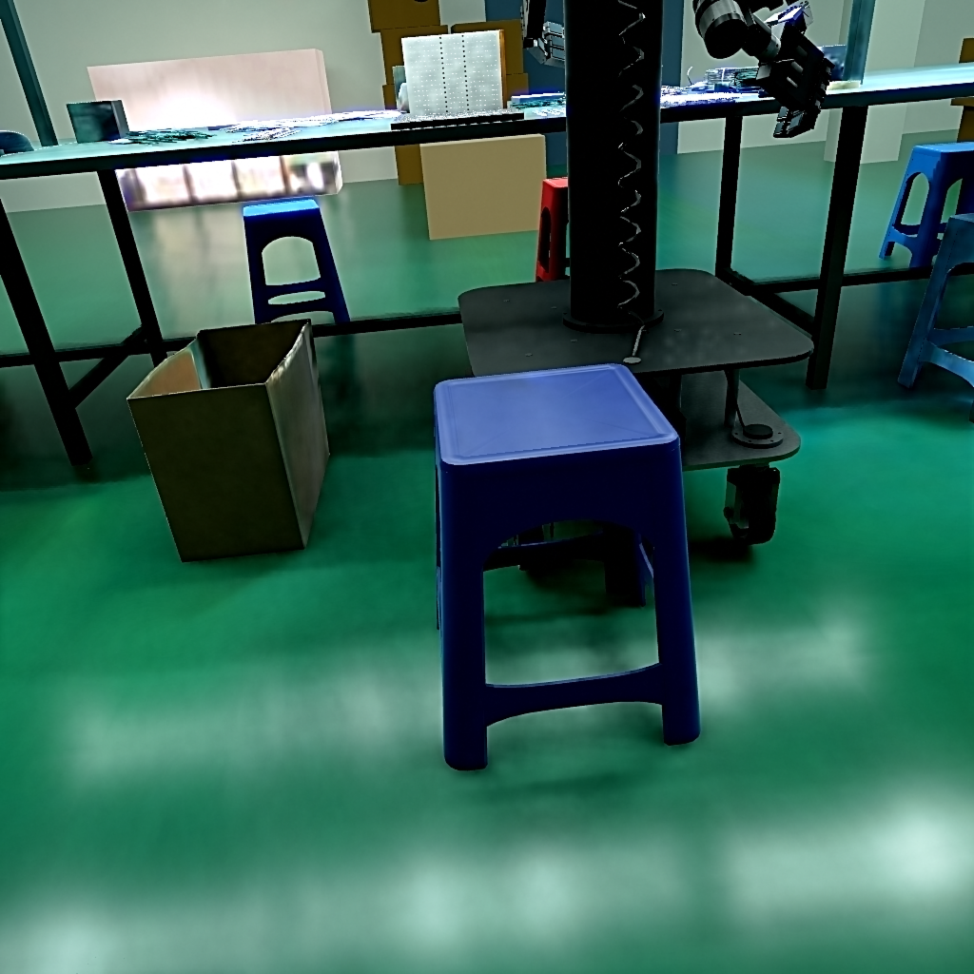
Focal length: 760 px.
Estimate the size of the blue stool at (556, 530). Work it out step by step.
Real span ≈ 46.4 cm
Endpoints: (545, 370), (569, 707)
Span in pixels = sqrt((569 - 545)^2 + (707 - 370)^2) = 338 px
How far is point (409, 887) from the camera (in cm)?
89.2
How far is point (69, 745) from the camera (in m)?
1.13
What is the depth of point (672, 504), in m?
0.90
